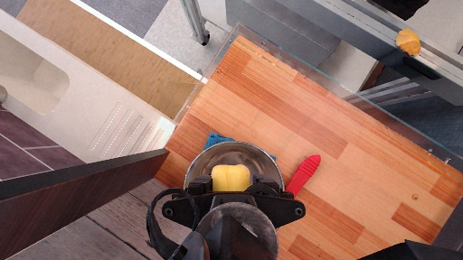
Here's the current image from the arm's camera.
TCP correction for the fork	0.097 m right, then 0.003 m up
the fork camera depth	0.247 m
